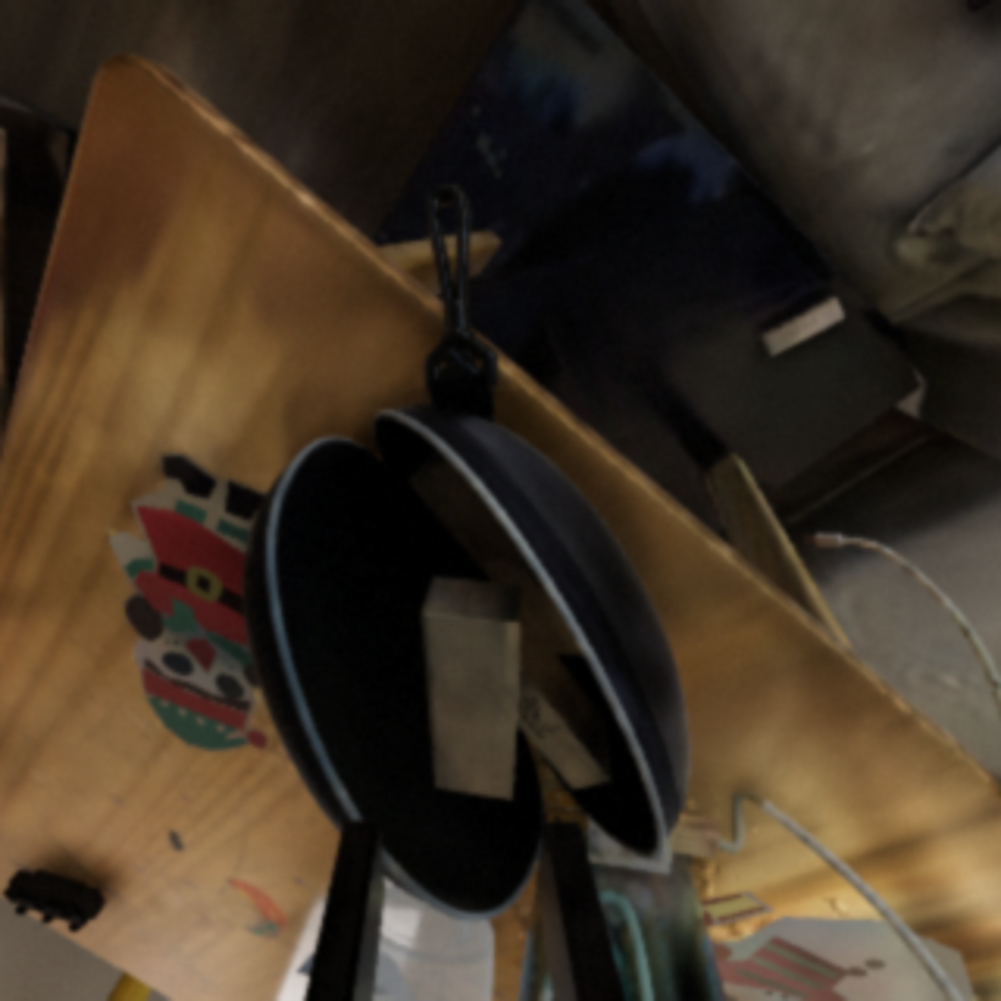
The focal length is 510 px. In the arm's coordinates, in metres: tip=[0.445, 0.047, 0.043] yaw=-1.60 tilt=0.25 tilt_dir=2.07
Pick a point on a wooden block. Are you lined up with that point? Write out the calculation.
Wooden block: pixel (467, 636)
Spot straight below the gripper: (491, 695)
Offset right in the image ≈ -0.007 m
Offset up in the image ≈ 0.021 m
Image right, in the arm's axes = (cos(yaw), sin(yaw)) = (cos(-1.60), sin(-1.60)) = (-0.029, -1.000)
Image up, in the arm's axes = (-sin(yaw), cos(yaw)) = (1.000, -0.029)
Move = offset right × image right + offset up × image up = -0.007 × (-0.029, -1.000) + 0.021 × (1.000, -0.029) = (0.021, 0.006) m
Goal = tip + move = (0.445, 0.047) + (0.021, 0.006) = (0.466, 0.053) m
Length of the move = √(0.021² + 0.006²) = 0.022 m
Lined up (within 0.02 m)? 0.022 ≥ 0.02, so no
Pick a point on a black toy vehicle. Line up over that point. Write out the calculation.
Black toy vehicle: pixel (73, 893)
Spot straight below the gripper: (491, 695)
Offset right in the image ≈ -0.297 m
Offset up in the image ≈ -0.312 m
Image right, in the arm's axes = (cos(yaw), sin(yaw)) = (cos(-1.60), sin(-1.60)) = (-0.029, -1.000)
Image up, in the arm's axes = (-sin(yaw), cos(yaw)) = (1.000, -0.029)
Move = offset right × image right + offset up × image up = -0.297 × (-0.029, -1.000) + (-0.312) × (1.000, -0.029) = (-0.303, 0.306) m
Goal = tip + move = (0.445, 0.047) + (-0.303, 0.306) = (0.142, 0.353) m
Length of the move = √((-0.303)² + 0.306²) = 0.431 m
Lined up before moving (within 0.02 m)? 0.431 ≥ 0.02, so no
